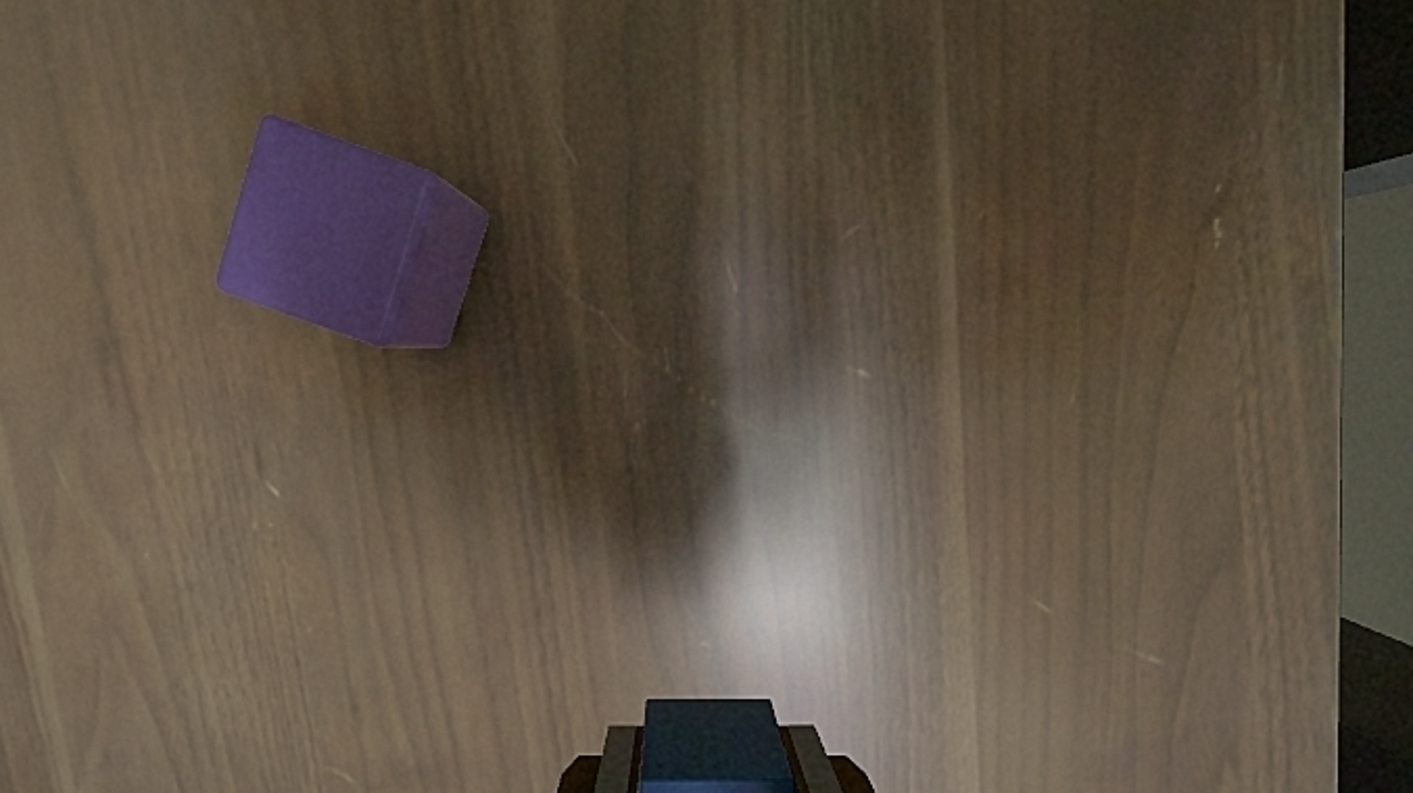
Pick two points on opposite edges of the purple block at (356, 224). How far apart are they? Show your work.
True size ≈ 4.1 cm
Opposite edges: (320, 327), (382, 154)
Apparent size = √((382 − 320)² + (327 − 154)²) = 184 px
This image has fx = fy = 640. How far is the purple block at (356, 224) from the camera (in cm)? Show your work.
Depth = focal length × true size / apparent size = 640 × 4.1 / 184 = 14.3 cm
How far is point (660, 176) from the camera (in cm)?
17.9
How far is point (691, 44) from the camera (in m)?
0.176
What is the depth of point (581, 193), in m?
0.180
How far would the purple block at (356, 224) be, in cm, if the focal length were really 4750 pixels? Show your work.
Depth = focal length × true size / apparent size = 4750 × 4.1 / 184 = 105.8 cm
